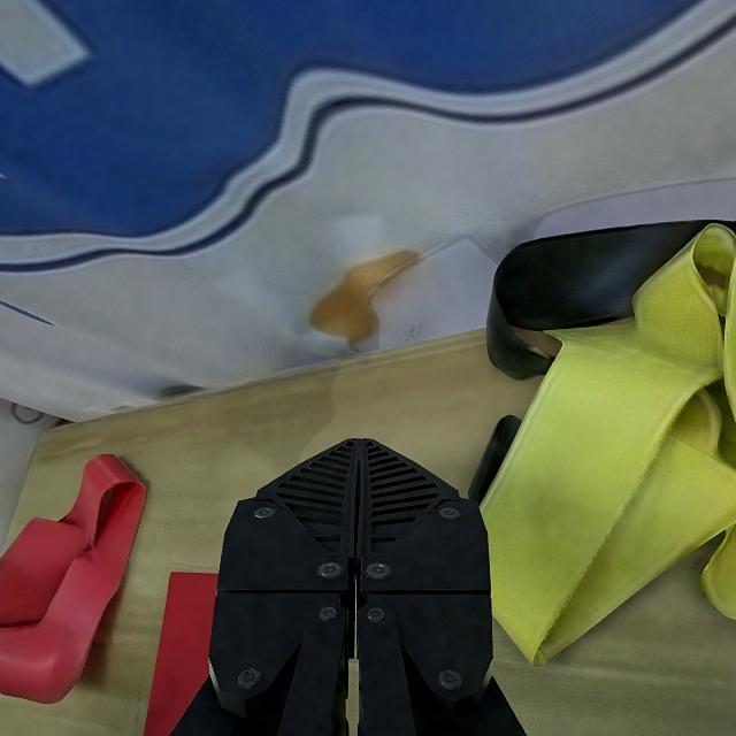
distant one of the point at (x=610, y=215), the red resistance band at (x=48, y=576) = red resistance band at (x=48, y=576)
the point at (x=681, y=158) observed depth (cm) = 20
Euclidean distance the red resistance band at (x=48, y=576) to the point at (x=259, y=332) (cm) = 27
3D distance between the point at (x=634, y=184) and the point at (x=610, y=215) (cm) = 2
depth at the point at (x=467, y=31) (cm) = 13
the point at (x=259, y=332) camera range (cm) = 31
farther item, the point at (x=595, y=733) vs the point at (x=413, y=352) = point at (x=413, y=352)
